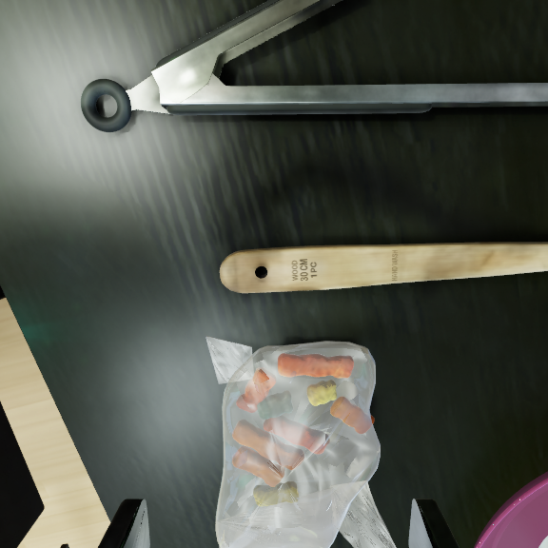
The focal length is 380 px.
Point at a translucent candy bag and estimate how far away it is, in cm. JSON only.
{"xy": [284, 457], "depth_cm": 19.8}
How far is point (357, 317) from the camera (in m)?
0.21
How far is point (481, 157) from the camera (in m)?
0.19
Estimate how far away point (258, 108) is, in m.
0.17
